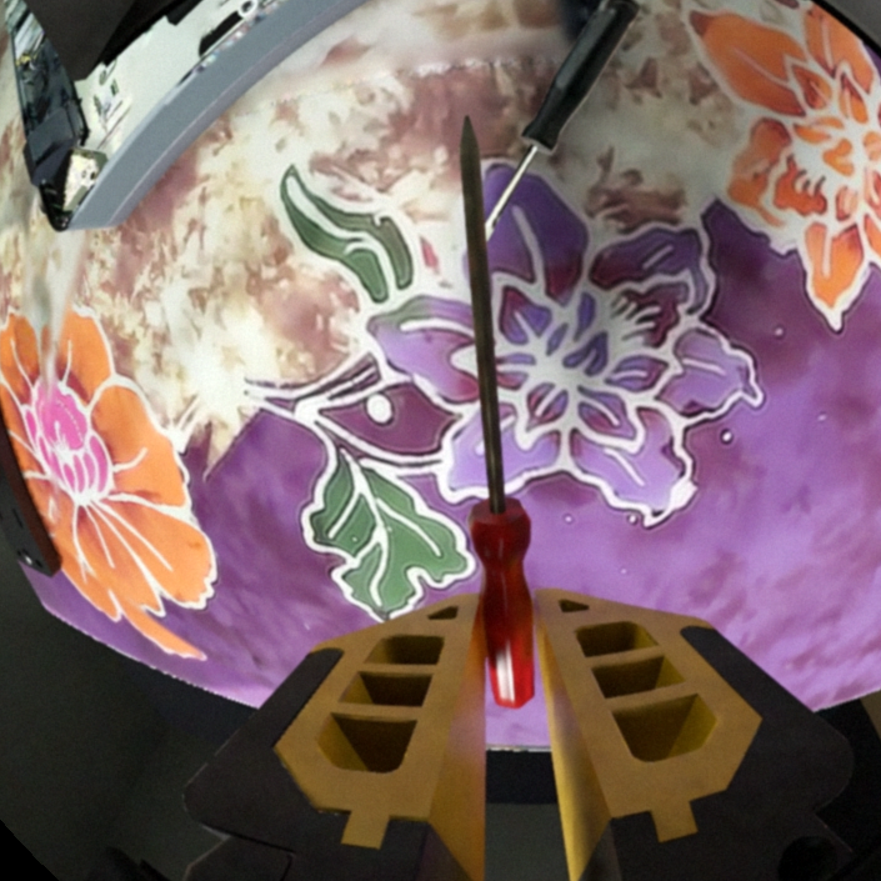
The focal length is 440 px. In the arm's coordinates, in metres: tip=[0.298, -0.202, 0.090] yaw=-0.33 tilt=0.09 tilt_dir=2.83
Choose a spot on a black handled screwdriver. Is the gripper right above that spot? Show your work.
Black handled screwdriver: at (601, 33)
Where the gripper would land: (513, 498)
Offset right in the image ≈ 0.029 m
Offset up in the image ≈ 0.125 m
Image right, in the arm's axes = (cos(yaw), sin(yaw)) = (cos(-0.33), sin(-0.33)) = (0.946, -0.324)
Image up, in the arm's axes = (-sin(yaw), cos(yaw)) = (0.324, 0.946)
Move = offset right · image right + offset up · image up = 0.029 · (0.946, -0.324) + 0.125 · (0.324, 0.946) = (0.068, 0.109) m
Target = tip + move = (0.298, -0.202) + (0.068, 0.109) = (0.366, -0.093) m
Length of the move = √(0.068² + 0.109²) = 0.128 m
Lined up (within 0.02 m)? 0.128 ≥ 0.02, so no
